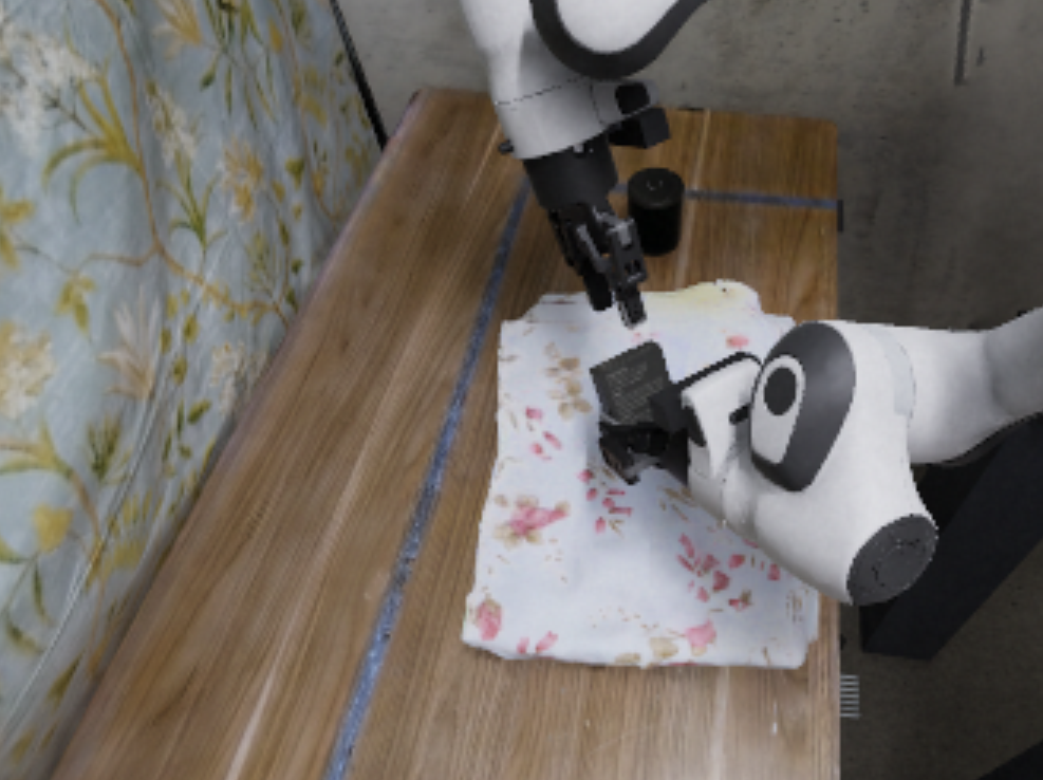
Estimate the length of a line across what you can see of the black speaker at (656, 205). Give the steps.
Actual size ≈ 12.1 cm
Edge pixels: (656, 168), (656, 256)
Size in pixels = 256 - 168 = 88 px
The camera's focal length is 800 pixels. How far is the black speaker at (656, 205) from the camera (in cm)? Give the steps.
Depth = focal length · actual size / size in pixels = 800 · 12.1 / 88 = 110.0 cm
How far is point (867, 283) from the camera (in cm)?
161.2
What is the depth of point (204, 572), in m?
0.878
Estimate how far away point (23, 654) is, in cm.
63.1
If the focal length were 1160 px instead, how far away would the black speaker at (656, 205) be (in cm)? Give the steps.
Depth = focal length · actual size / size in pixels = 1160 · 12.1 / 88 = 159.5 cm
